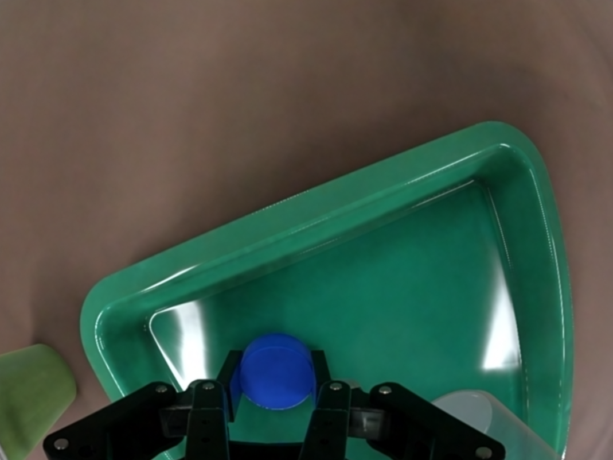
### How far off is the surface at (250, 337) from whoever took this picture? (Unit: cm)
The camera is 15.4 cm from the surface at (250, 337).

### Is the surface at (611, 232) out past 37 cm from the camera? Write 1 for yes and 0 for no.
0

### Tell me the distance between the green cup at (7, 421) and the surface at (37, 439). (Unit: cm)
The distance is about 3.1 cm.

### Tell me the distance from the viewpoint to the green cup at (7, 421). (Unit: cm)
Its depth is about 7.9 cm.

